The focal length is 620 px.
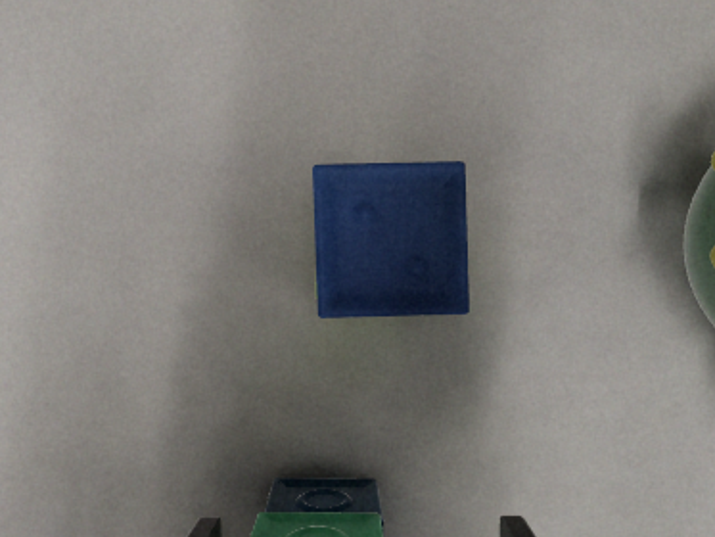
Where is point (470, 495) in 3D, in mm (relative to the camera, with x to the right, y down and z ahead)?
(60, 120, 326)

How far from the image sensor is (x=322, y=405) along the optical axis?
0.324 m

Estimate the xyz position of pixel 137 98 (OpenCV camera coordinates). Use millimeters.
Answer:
(-112, -86, 322)

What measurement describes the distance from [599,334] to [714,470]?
9.6 centimetres

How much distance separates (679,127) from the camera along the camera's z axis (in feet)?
1.073

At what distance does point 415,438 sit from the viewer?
0.325m

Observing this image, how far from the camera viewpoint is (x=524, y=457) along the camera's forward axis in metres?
0.326

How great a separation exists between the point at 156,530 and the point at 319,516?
0.359 feet

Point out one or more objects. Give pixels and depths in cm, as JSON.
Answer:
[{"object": "blue toy block", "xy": [420, 231], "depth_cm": 21.9}]

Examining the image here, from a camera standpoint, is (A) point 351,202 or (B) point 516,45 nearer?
(A) point 351,202

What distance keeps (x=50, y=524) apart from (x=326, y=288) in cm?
22.1

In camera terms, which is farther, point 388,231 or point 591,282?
point 591,282

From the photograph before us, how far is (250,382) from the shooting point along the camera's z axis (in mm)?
323

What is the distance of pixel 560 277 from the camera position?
1.070 ft

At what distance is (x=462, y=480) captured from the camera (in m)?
0.325

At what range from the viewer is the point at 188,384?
323 mm

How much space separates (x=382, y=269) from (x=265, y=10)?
17.7 centimetres
